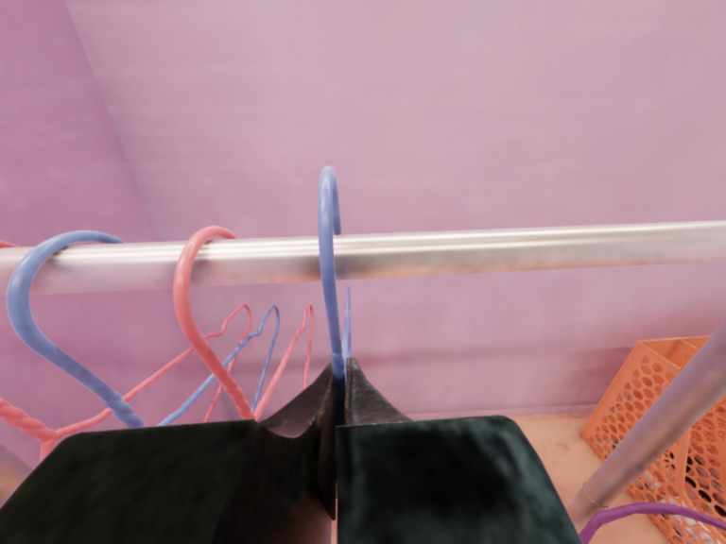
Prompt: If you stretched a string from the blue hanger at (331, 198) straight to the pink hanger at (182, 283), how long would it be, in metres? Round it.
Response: 0.06 m

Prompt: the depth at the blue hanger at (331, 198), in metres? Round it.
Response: 0.07 m

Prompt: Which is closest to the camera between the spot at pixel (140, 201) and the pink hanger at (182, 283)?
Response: the pink hanger at (182, 283)

